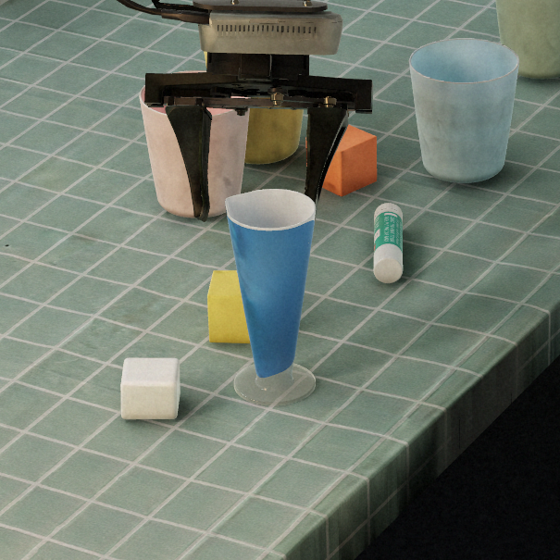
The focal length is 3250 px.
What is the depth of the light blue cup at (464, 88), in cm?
231.5
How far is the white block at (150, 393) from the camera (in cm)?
207.8
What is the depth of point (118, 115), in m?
2.37
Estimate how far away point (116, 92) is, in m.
2.40
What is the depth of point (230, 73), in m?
2.03
